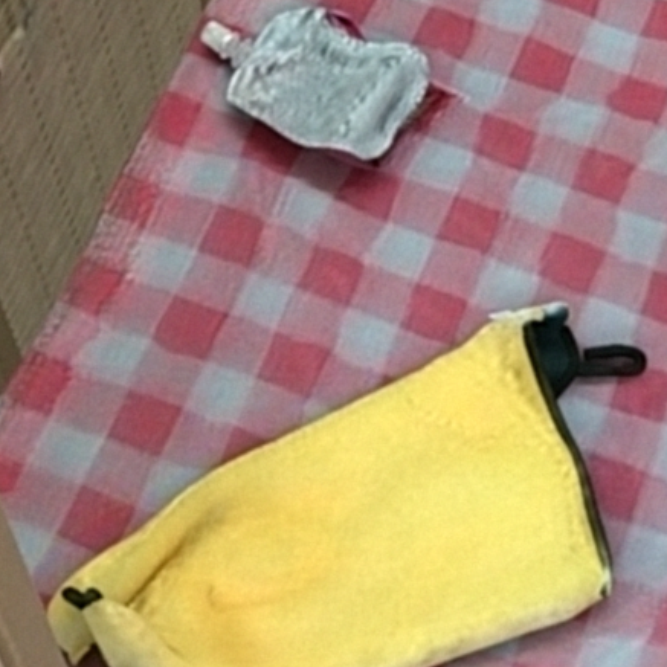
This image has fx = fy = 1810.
Operator: Quick sanity check: the yellow cloth at (298, 605) more than 1800 millimeters out from the camera? (yes/no)
Robot: no
Operator: Quick sanity check: the spot at (397, 606) more than 1800 millimeters out from the camera? (yes/no)
Robot: no
Operator: Quick sanity check: the spot at (312, 615) more than 500 millimeters out from the camera? (yes/no)
Robot: yes
Operator: Quick sanity check: the spot at (368, 95) more than 3000 millimeters out from the camera? (yes/no)
Robot: no
Operator: Quick sanity check: the spot at (412, 87) more than 400 millimeters out from the camera? (yes/no)
Robot: yes
Operator: Quick sanity check: the spot at (103, 626) more than 1000 millimeters out from the camera? (yes/no)
Robot: no
